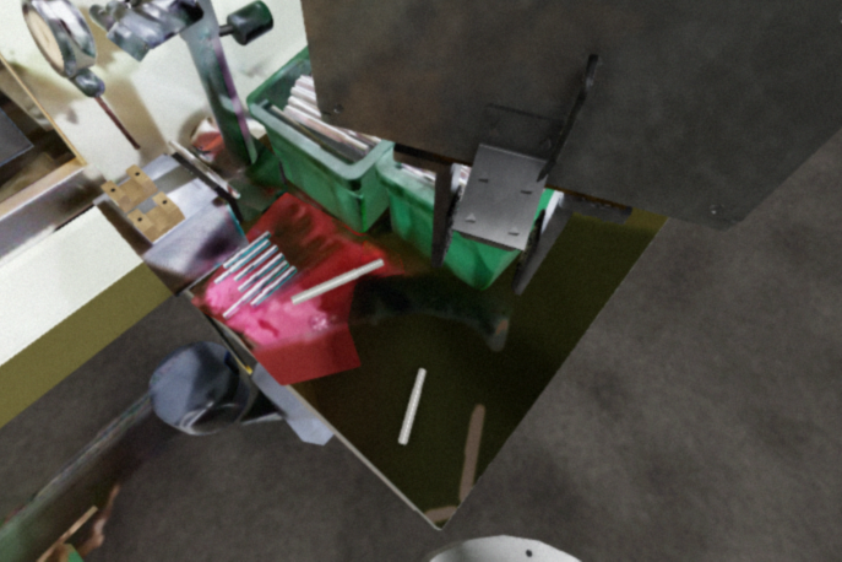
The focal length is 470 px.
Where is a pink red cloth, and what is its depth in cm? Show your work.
Position in the image: (294, 340)
Edges: (255, 356), (358, 233)
Size in pixels = √((358 − 255)² + (356 − 233)²) = 160 px
True size ≈ 20.8 cm
Distance = focal length × true size / size in pixels = 470 × 20.8 / 160 = 61.1 cm
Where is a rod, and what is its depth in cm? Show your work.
Position in the image: (408, 422)
Edges: (402, 444), (423, 369)
Size in pixels = √((423 − 402)² + (444 − 369)²) = 78 px
True size ≈ 8.4 cm
Distance = focal length × true size / size in pixels = 470 × 8.4 / 78 = 50.6 cm
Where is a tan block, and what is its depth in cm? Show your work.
Position in the image: (139, 179)
Edges: (112, 199), (148, 175)
Size in pixels = √((148 − 112)² + (199 − 175)²) = 43 px
True size ≈ 4.6 cm
Distance = focal length × true size / size in pixels = 470 × 4.6 / 43 = 50.3 cm
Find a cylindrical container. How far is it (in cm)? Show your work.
Position in the image: (216, 388)
Edges: (165, 356), (232, 423)
Size in pixels = √((232 − 165)² + (423 − 356)²) = 95 px
True size ≈ 24.1 cm
Distance = focal length × true size / size in pixels = 470 × 24.1 / 95 = 119.2 cm
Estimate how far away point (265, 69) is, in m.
0.668
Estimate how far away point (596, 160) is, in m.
0.167
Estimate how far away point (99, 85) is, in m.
0.385
